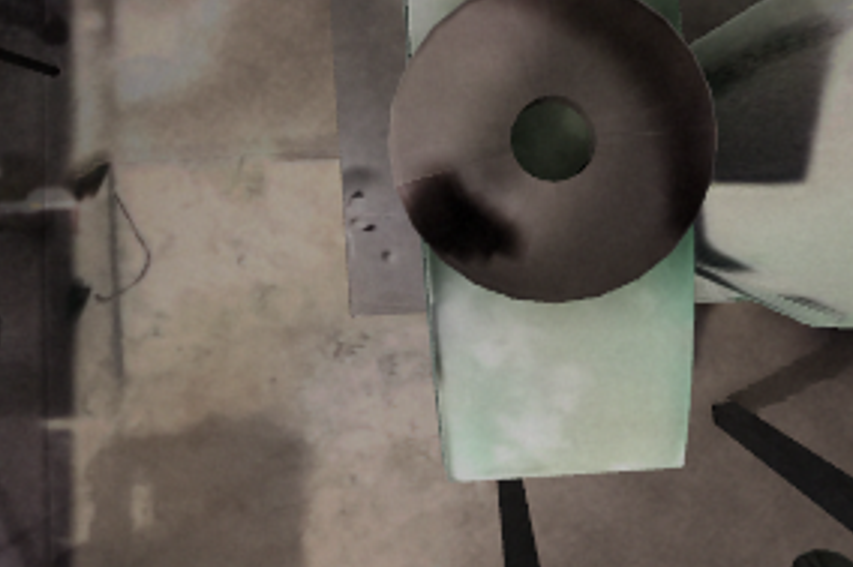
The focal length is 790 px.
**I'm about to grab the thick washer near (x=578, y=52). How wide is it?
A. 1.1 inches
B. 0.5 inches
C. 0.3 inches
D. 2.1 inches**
D.

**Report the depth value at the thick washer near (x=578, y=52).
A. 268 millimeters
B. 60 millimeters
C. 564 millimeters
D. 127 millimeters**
D.

